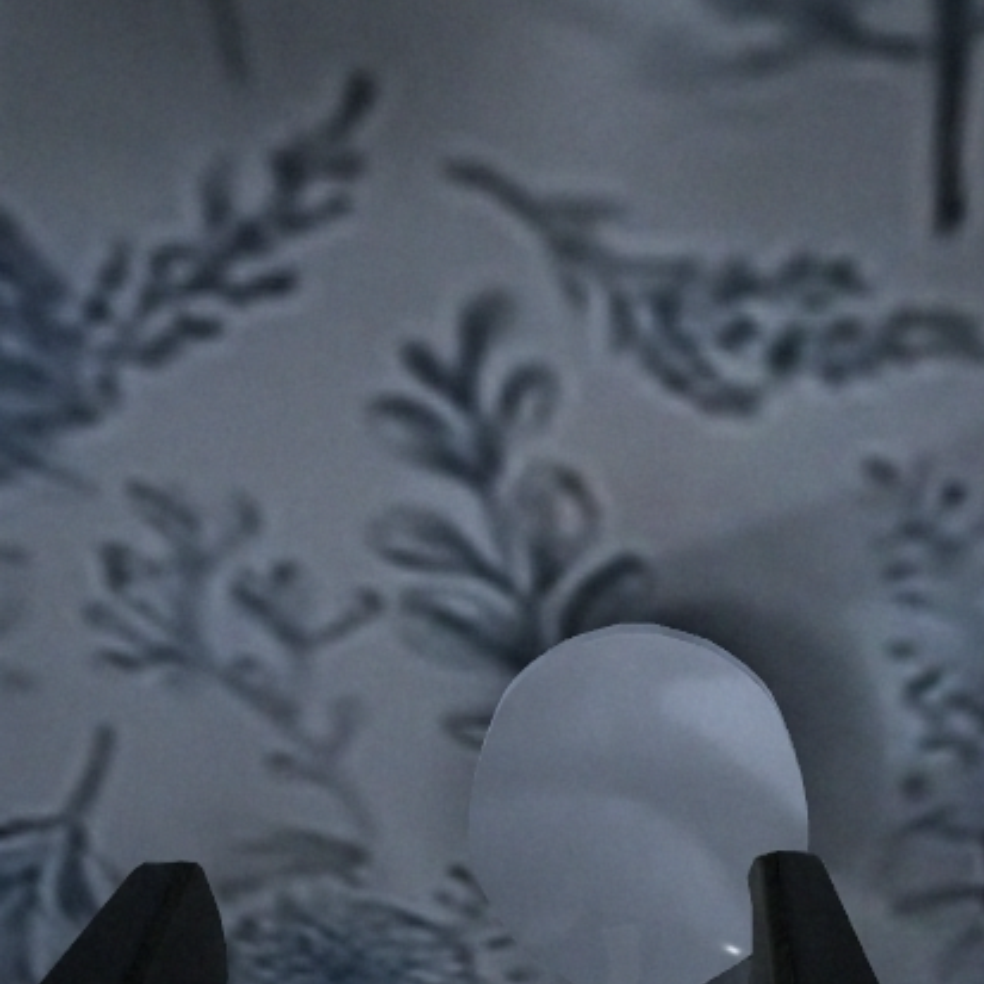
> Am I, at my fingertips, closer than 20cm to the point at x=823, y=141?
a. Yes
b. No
a. Yes
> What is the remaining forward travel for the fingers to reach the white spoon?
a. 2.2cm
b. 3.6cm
a. 2.2cm
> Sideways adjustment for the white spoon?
right by 1.0cm
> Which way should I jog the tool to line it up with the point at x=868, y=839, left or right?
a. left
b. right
b. right
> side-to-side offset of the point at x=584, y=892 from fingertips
right by 0.8cm
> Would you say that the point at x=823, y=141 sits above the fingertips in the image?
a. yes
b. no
a. yes
